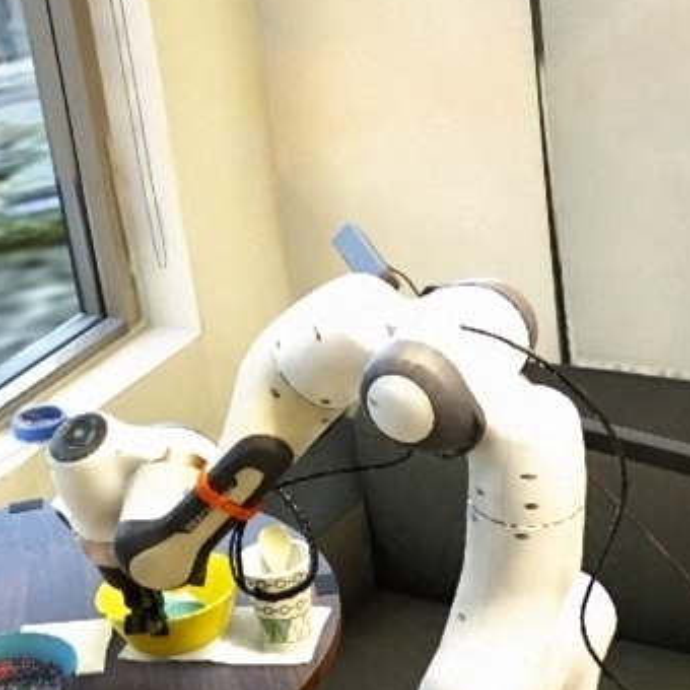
<question>Q: distance between point (684, 203) and the white paper towel located at (244, 648)? Report lengths in centimetres. Reply in plain English.</question>
<answer>About 146 cm, straight-line.</answer>
<question>how far between point (360, 457) and point (370, 550)
Report lengths in centimetres. Reply in plain English.</question>
<answer>About 18 cm, straight-line.</answer>
<question>dist point (514, 555) to point (457, 139)? Report lengths in centimetres. Reply in plain English.</question>
<answer>About 194 cm, straight-line.</answer>
<question>Estimate depth: the white paper towel located at (244, 648). Report lengths in centimetres. Reply in plain English.</question>
<answer>Approximately 255 cm.</answer>
<question>how about point (473, 248), is it farther than 900 cm from the camera
Reply YES or NO.</question>
<answer>NO</answer>
